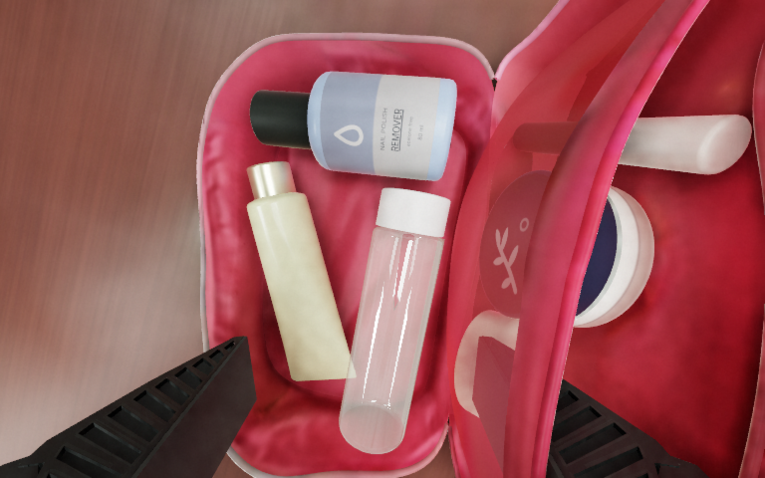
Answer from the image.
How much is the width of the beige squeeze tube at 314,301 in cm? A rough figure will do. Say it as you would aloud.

Three centimetres.

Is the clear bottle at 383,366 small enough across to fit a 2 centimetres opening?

No.

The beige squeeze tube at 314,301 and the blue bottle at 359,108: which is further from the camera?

The beige squeeze tube.

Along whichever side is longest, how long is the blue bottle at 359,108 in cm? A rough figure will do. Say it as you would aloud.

Six centimetres.

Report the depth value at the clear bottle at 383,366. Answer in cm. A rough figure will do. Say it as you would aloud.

Thirteen centimetres.

